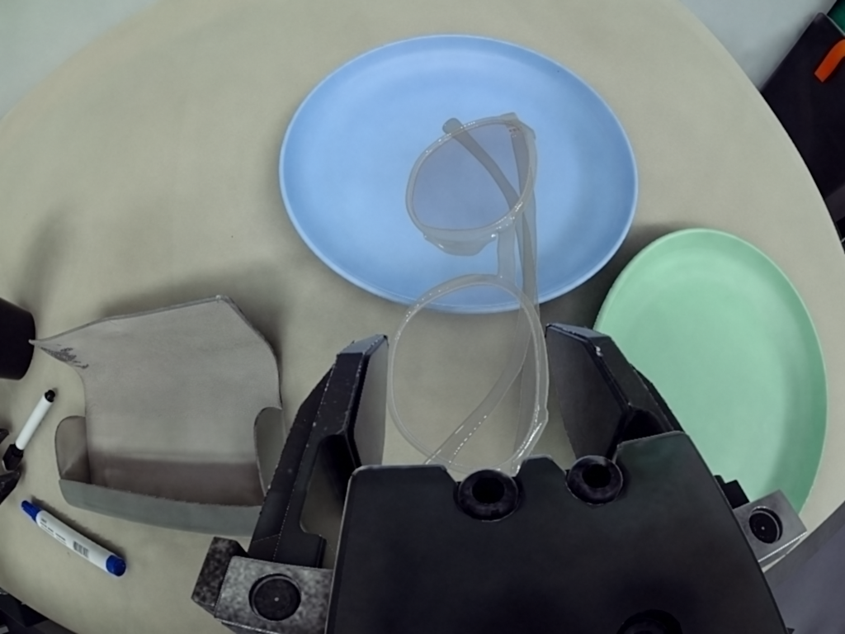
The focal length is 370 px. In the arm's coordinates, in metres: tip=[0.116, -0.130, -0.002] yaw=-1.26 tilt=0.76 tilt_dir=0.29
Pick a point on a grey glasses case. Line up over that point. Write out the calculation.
Grey glasses case: pixel (208, 409)
Spot straight below the gripper: (453, 366)
Gap right in the image ≈ -0.124 m
Gap up in the image ≈ -0.021 m
Image right, in the arm's axes = (cos(yaw), sin(yaw)) = (cos(-1.26), sin(-1.26)) = (0.306, -0.952)
Image up, in the arm's axes = (-sin(yaw), cos(yaw)) = (0.952, 0.306)
Move = gap right × image right + gap up × image up = -0.124 × (0.306, -0.952) + (-0.021) × (0.952, 0.306) = (-0.058, 0.112) m
Target = tip + move = (0.116, -0.130) + (-0.058, 0.112) = (0.058, -0.018) m
Length of the move = √((-0.058)² + 0.112²) = 0.126 m
Lined up before moving (within 0.02 m)? 0.126 ≥ 0.02, so no
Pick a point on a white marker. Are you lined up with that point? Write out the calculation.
White marker: pixel (41, 411)
Spot straight below the gripper: (453, 366)
Gap right in the image ≈ -0.288 m
Gap up in the image ≈ -0.036 m
Image right, in the arm's axes = (cos(yaw), sin(yaw)) = (cos(-1.26), sin(-1.26)) = (0.306, -0.952)
Image up, in the arm's axes = (-sin(yaw), cos(yaw)) = (0.952, 0.306)
Move = gap right × image right + gap up × image up = -0.288 × (0.306, -0.952) + (-0.036) × (0.952, 0.306) = (-0.122, 0.263) m
Target = tip + move = (0.116, -0.130) + (-0.122, 0.263) = (-0.006, 0.133) m
Length of the move = √((-0.122)² + 0.263²) = 0.290 m
Lined up (within 0.02 m)? 0.290 ≥ 0.02, so no
